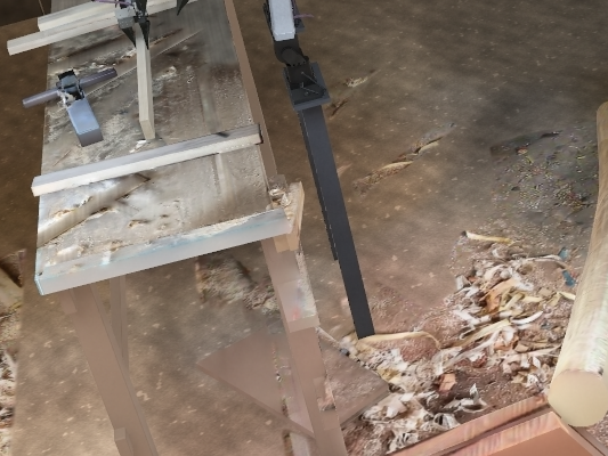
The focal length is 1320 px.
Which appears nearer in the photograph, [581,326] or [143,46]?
[581,326]

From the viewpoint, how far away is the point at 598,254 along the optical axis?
3.058 m

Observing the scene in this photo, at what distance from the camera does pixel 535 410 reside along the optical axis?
243.8 centimetres

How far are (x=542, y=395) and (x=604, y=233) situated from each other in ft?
2.773

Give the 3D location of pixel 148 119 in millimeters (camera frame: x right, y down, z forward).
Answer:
(-386, -271, 3277)

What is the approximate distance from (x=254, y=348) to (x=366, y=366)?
37.5 cm

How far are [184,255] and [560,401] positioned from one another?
0.898 meters

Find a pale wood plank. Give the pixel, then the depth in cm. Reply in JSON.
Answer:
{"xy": [143, 97], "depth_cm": 336.0}

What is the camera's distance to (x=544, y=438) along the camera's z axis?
2390 mm

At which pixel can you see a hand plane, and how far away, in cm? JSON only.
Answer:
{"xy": [83, 117], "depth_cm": 344.5}

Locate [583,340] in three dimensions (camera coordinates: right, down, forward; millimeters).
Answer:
(542, 218, 2563)

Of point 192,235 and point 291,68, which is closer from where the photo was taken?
point 192,235

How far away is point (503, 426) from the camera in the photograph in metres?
2.435

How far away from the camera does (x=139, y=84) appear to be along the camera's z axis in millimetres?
3412

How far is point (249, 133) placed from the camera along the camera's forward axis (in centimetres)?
320.0

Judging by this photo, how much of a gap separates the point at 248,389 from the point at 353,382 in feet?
1.002

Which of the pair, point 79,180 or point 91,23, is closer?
point 79,180

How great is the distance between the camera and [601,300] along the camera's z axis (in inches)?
108.81

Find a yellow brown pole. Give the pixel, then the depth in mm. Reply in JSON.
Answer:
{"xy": [591, 309], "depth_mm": 2717}

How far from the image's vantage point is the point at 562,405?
2.440 m
